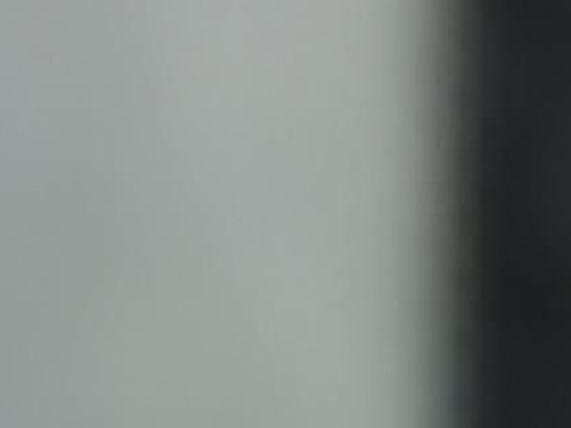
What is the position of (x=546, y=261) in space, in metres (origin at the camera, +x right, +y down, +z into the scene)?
(0.179, 0.033, 1.713)

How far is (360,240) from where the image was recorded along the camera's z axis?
1585mm

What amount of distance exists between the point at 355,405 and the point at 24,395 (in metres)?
0.27

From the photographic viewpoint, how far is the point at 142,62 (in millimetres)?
1464

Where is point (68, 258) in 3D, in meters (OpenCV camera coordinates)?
(-0.123, 0.026, 1.418)

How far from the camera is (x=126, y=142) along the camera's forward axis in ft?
4.76

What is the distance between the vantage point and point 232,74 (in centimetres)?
151.4

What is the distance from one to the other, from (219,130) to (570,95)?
337mm

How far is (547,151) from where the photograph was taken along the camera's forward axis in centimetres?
172.0

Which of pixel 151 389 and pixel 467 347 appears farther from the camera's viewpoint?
pixel 467 347

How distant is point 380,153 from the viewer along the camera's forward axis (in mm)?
1602

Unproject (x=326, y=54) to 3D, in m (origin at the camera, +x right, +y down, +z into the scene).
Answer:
(0.026, -0.101, 1.572)

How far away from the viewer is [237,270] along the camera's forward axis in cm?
150.9

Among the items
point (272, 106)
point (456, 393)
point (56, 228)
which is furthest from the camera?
point (456, 393)

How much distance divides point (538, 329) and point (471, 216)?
101 mm

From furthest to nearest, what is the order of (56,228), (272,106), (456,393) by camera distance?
(456,393) → (272,106) → (56,228)

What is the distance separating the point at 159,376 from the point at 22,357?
103mm

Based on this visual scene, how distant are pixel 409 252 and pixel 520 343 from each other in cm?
12.4

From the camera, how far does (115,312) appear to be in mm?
1440

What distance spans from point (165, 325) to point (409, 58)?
277 millimetres

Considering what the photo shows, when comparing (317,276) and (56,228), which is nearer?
(56,228)

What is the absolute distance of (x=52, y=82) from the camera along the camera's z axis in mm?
1416
